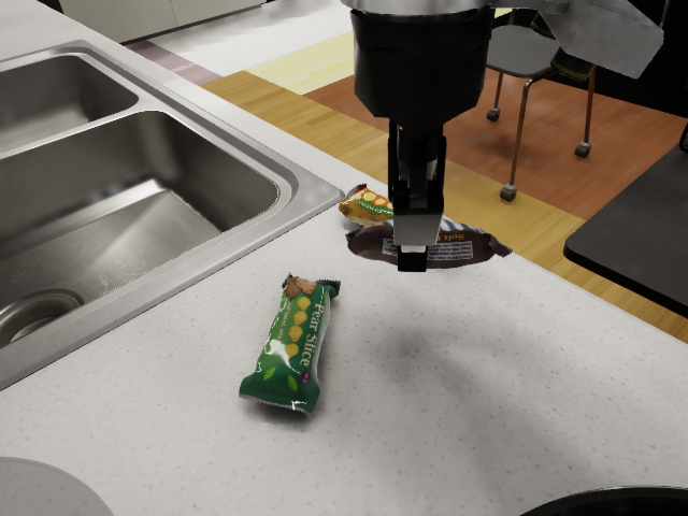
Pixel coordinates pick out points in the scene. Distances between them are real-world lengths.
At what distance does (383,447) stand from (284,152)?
40.5 centimetres

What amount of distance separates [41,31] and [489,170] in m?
1.669

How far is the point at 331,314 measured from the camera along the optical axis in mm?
412

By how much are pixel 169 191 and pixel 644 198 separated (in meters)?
0.698

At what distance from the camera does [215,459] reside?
0.323m

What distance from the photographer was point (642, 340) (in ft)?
1.222

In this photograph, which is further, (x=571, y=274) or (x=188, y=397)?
(x=571, y=274)

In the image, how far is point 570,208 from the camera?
6.307 feet

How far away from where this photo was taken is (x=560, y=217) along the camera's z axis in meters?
1.881

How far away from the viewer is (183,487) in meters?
0.310

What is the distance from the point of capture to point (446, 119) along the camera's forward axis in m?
0.270

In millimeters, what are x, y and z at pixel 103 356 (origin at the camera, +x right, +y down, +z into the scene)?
(-187, 77, 393)

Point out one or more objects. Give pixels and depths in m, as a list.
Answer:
- green snack bar (305, 311): 0.382 m
- rolling chair (522, 54): 1.880 m

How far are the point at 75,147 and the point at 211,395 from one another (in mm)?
527

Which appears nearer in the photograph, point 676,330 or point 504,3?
point 504,3

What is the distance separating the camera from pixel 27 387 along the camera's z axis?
1.231 feet

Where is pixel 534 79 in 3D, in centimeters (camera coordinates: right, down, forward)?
(66.6, -62.4, 176.0)

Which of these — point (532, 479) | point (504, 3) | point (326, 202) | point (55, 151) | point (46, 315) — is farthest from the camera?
point (55, 151)
